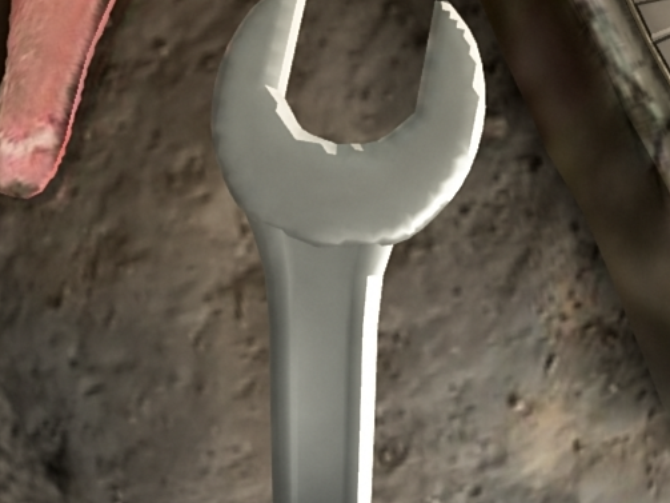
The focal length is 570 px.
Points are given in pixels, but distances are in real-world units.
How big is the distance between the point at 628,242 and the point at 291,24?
0.084 m

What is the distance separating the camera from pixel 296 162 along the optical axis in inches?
3.38

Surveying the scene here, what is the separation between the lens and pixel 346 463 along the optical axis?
0.087 metres

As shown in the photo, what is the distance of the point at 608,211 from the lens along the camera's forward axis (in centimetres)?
11.9

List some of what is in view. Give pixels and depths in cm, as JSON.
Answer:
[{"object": "silver open end wrench", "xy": [323, 319], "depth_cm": 8.7}]

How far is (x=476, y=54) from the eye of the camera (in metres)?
0.083

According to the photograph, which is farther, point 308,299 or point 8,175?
point 8,175

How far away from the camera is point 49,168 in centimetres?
12.1

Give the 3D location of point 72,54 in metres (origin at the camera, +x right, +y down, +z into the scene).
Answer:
(-0.059, -0.046, 0.116)

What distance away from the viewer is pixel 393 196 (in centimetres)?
8.4

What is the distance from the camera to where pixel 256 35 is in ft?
0.283

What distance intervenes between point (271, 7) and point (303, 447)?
2.78 inches

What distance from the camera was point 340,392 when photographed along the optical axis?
8.7 cm

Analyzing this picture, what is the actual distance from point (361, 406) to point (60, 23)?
0.105 metres

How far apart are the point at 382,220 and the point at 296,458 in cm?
4.0

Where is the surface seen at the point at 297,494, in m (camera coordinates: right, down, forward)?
(-0.006, 0.040, 0.089)
